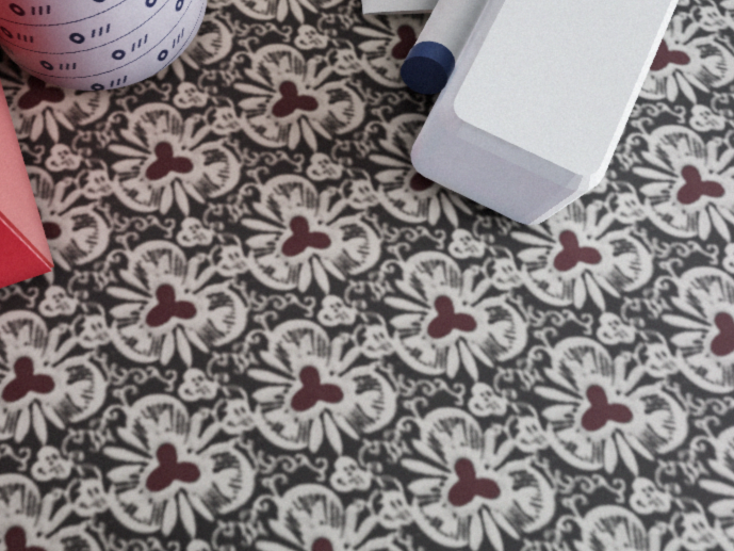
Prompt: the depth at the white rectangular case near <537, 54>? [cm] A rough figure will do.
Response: About 17 centimetres.

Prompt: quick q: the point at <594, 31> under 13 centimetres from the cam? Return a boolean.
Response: False

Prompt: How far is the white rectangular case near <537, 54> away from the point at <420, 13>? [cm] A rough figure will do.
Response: About 5 centimetres.

